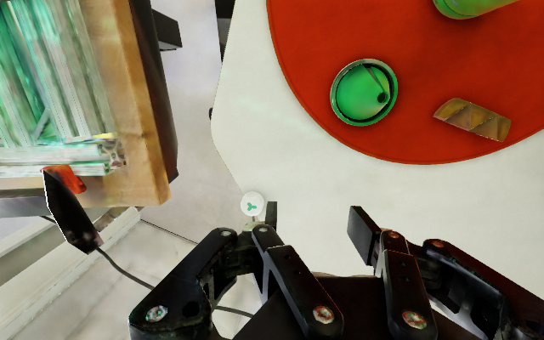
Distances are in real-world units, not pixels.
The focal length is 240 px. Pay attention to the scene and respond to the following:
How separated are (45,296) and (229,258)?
3.356 ft

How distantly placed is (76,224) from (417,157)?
403 millimetres

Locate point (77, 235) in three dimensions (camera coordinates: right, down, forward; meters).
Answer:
(-0.219, 0.073, 0.265)

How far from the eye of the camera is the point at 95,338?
2.501ft

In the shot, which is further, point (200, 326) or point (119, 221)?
point (119, 221)

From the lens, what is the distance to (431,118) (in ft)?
0.88

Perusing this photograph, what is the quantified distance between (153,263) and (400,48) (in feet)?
3.90

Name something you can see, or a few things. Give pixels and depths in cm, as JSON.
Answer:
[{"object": "small white bottle cap", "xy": [252, 207], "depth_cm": 31.8}, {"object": "green cone", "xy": [366, 88], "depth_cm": 21.5}]

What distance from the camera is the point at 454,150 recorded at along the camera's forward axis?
0.28 meters

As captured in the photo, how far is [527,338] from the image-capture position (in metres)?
0.07

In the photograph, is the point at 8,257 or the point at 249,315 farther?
the point at 8,257

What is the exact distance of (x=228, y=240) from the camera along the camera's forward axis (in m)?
0.11

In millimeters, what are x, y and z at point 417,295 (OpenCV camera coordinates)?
(47, 41, 76)

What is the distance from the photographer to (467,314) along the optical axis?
97 mm

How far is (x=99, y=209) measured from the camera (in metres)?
1.15

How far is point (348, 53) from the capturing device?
25.3 cm

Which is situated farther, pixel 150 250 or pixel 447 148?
pixel 150 250

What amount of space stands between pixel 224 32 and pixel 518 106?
2.574 ft
